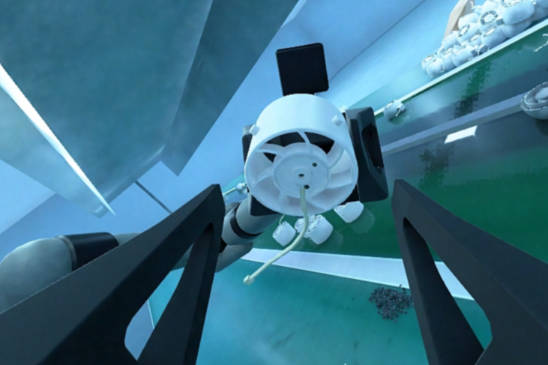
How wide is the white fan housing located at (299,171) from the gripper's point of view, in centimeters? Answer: 4.5
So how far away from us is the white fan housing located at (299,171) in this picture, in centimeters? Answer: 12.7
